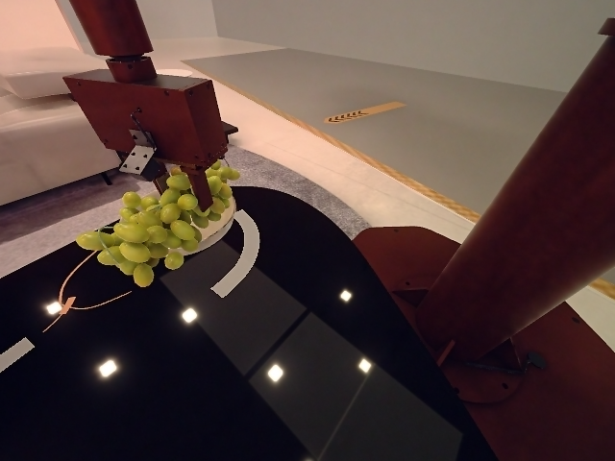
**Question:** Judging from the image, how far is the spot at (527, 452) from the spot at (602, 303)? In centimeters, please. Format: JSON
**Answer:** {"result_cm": 84.0}

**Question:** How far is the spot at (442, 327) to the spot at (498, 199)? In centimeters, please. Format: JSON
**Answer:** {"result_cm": 23.1}

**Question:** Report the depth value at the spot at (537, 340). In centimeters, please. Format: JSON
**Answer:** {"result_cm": 47.0}

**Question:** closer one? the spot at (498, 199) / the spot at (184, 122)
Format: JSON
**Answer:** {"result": "spot at (184, 122)"}

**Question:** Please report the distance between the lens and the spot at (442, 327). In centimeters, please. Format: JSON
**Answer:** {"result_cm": 40.1}

